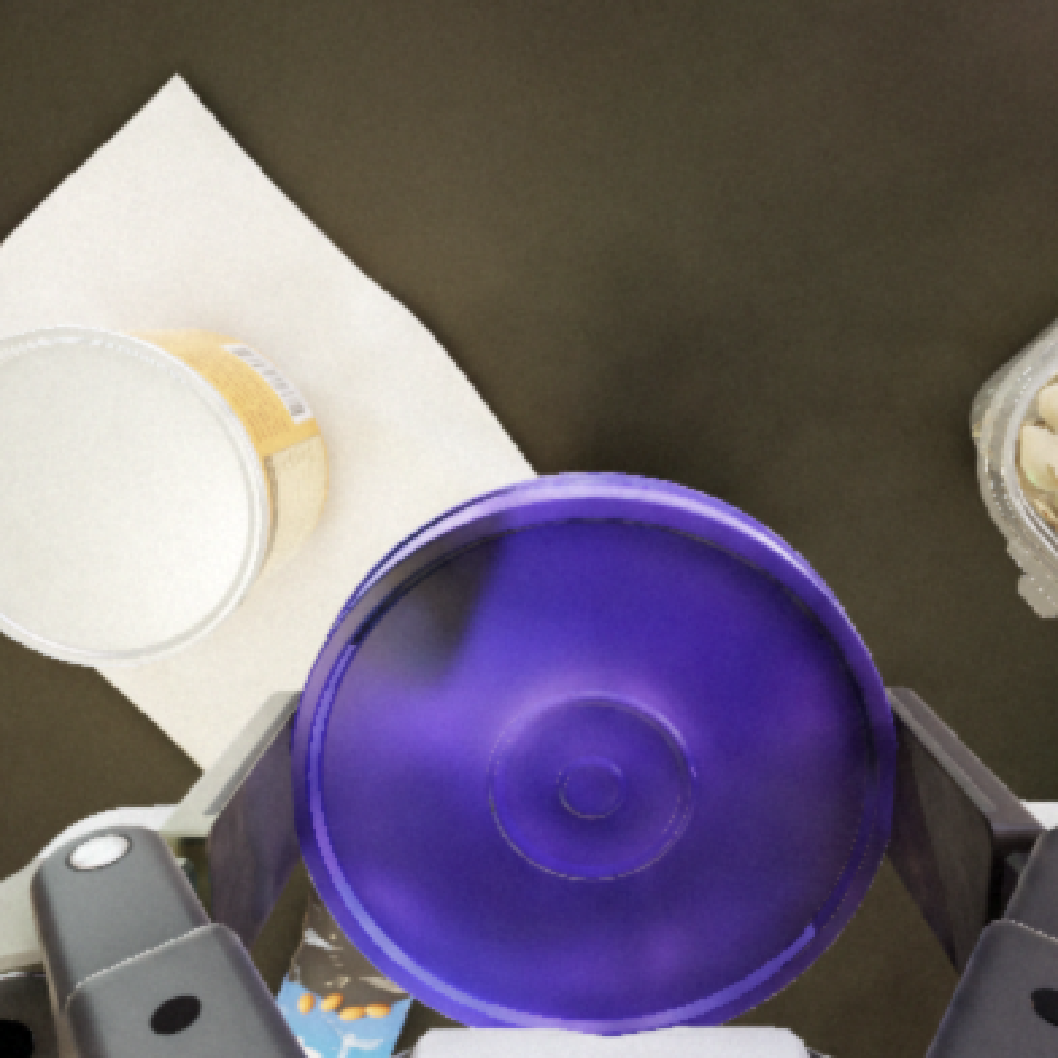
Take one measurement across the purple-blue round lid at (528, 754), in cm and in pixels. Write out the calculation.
Real span ≈ 8.4 cm
Edges: (292, 754), (896, 754)
Span in pixels = 896 - 292 = 604 px
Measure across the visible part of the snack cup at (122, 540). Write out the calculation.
Real span ≈ 8.5 cm
Edges: (122, 332), (122, 666)
Span in pixels = 666 - 332 = 334 px
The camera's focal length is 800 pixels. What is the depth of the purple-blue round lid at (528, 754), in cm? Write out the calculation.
Distance = focal length · real span / span in pixels = 800 · 8.4 / 604 = 11.1 cm
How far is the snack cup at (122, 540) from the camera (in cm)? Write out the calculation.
Distance = focal length · real span / span in pixels = 800 · 8.5 / 334 = 20.4 cm
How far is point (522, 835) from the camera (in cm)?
11.6
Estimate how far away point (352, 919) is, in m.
0.12
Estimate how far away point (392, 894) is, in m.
0.12
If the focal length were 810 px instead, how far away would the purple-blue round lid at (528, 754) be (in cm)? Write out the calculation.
Distance = focal length · real span / span in pixels = 810 · 8.4 / 604 = 11.3 cm
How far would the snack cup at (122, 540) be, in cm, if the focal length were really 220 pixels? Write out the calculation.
Distance = focal length · real span / span in pixels = 220 · 8.5 / 334 = 5.6 cm
